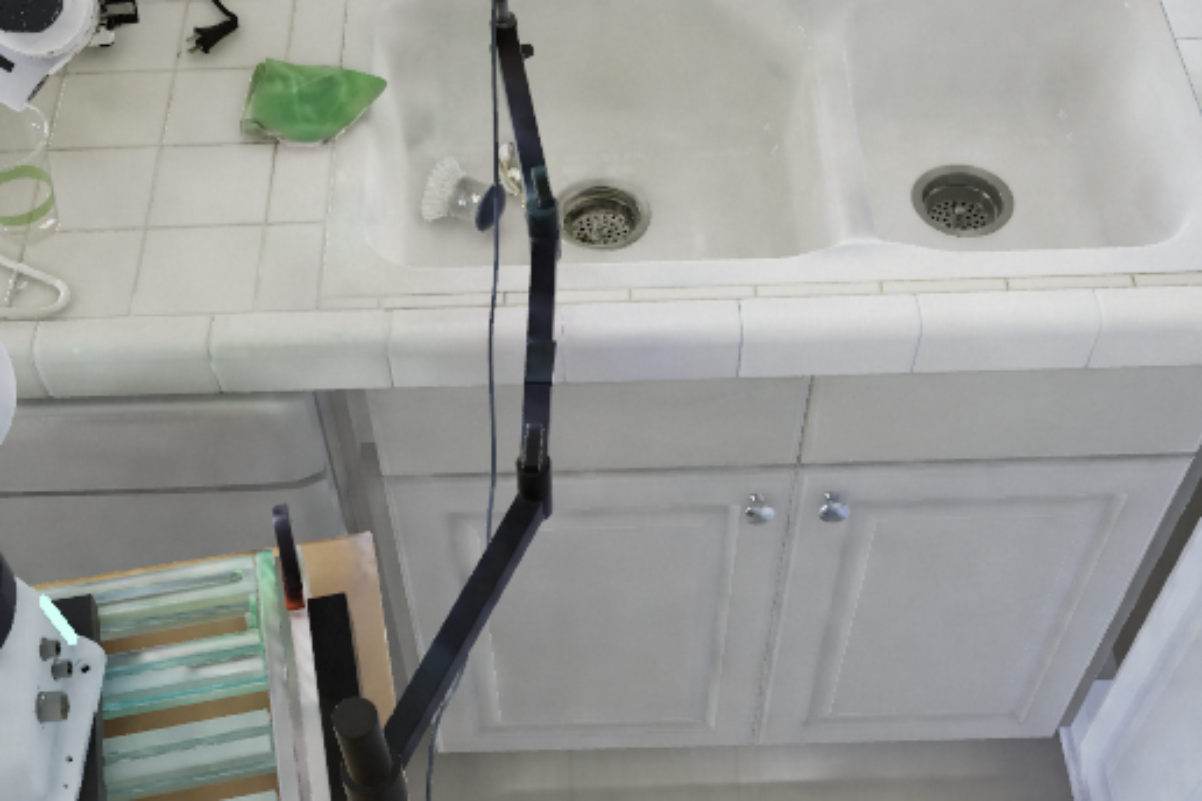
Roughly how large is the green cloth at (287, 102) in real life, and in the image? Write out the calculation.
Actual span ≈ 12.3 cm
Edges: (244, 97), (362, 113)
Span in the image = √((362 - 244)² + (113 - 97)²) = 119 px
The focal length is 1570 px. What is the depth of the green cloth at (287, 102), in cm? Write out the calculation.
Distance = focal length × actual span / span in the image = 1570 × 12.3 / 119 = 162.3 cm
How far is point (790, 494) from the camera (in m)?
1.607
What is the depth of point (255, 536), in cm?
161.1
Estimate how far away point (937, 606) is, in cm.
178.3
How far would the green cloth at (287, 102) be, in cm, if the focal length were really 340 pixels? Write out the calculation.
Distance = focal length × actual span / span in the image = 340 × 12.3 / 119 = 35.1 cm
